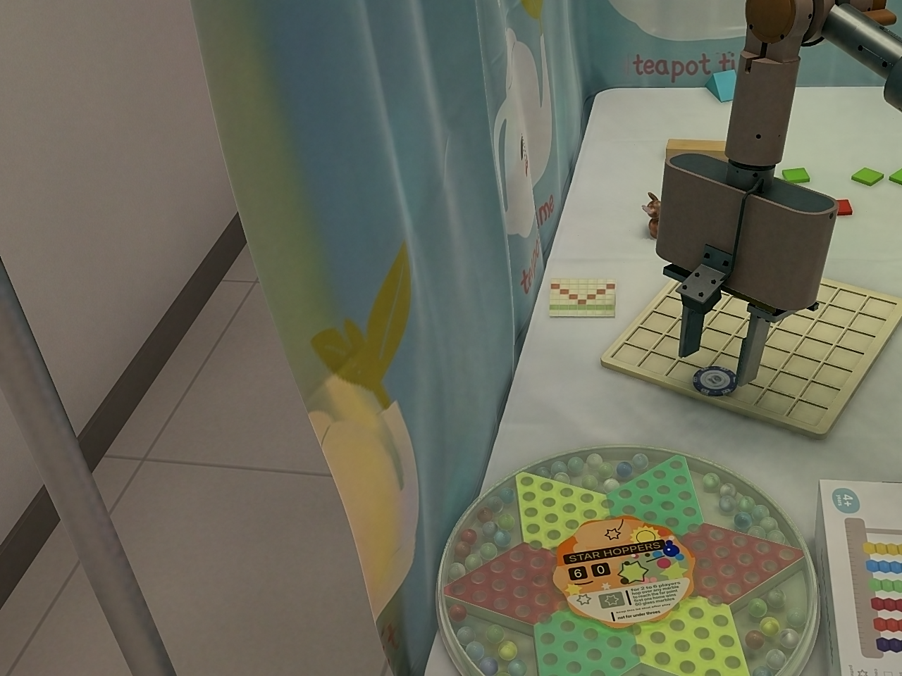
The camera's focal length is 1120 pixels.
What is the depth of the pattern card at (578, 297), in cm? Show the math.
True span ≈ 6.8 cm
Endpoints: (549, 297), (615, 297)
Span in the image = 615 − 549 = 66 px
Distance from the camera = focal length × true span / span in the image = 1120 × 6.8 / 66 = 115.4 cm
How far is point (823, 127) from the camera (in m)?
1.388
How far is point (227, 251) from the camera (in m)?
2.662
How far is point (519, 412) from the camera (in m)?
1.028
